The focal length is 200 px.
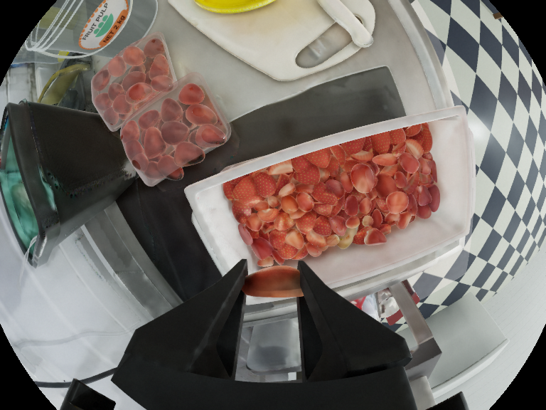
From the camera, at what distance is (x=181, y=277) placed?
0.366m

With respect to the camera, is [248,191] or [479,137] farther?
[479,137]

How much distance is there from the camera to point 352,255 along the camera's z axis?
23.8 centimetres

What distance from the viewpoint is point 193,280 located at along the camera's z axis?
367mm

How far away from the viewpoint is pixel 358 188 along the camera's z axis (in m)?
0.207

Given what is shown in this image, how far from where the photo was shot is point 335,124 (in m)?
0.251

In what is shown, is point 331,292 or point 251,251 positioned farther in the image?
point 251,251

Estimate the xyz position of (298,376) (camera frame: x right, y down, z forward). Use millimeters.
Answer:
(115, 779, 702)

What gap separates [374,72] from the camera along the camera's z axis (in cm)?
21.9

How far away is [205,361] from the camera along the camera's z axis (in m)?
0.042

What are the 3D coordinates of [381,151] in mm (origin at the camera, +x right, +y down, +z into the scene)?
(123, -61, 205)

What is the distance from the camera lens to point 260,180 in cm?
22.5

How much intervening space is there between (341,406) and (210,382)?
0.028 metres

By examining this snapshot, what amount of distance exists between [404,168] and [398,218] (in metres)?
0.064

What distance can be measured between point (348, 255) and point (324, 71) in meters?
0.244

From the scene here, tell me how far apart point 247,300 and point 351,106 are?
283 mm

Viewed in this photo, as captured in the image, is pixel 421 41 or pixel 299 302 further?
pixel 421 41
